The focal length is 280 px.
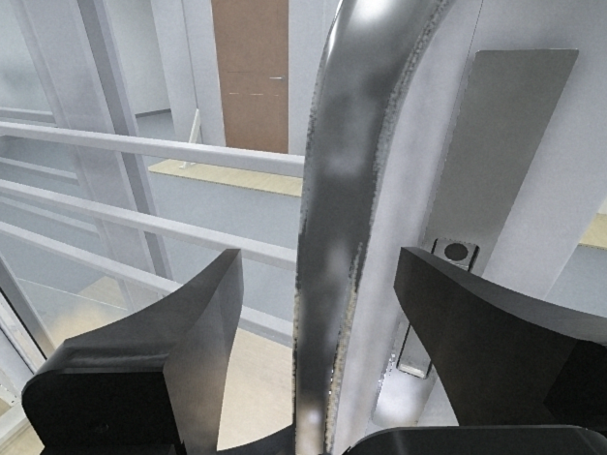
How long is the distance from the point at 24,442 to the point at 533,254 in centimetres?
143.0

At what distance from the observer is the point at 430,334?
10.0cm

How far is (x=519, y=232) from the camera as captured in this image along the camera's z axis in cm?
11.9

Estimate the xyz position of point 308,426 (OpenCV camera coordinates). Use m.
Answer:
(0.002, 0.092, 0.132)

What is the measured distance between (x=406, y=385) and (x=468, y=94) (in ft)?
0.533

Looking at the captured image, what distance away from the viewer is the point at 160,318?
0.060 meters

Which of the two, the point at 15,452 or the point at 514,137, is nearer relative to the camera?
the point at 514,137

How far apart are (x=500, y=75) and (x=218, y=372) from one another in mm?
128

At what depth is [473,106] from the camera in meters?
0.104

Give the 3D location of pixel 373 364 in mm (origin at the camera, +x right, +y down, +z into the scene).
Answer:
(44, 88, 187)

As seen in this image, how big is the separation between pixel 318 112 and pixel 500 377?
2.95 inches

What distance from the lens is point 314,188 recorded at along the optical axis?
7.5cm

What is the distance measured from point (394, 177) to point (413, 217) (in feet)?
0.067

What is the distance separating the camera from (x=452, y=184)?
11.8 cm

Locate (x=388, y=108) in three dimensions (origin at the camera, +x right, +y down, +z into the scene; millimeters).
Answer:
(18, -25, 62)

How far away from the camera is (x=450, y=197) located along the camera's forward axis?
4.73 inches

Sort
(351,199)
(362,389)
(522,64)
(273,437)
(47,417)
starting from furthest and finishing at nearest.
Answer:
(362,389) → (273,437) → (522,64) → (351,199) → (47,417)

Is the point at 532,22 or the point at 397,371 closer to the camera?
the point at 532,22

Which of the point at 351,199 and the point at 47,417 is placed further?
the point at 351,199

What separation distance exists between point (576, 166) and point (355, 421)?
218 mm

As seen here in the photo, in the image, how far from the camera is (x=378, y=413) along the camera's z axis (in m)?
0.202

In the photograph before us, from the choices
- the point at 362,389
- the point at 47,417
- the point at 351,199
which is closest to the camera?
the point at 47,417

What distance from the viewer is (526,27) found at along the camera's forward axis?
0.303 feet
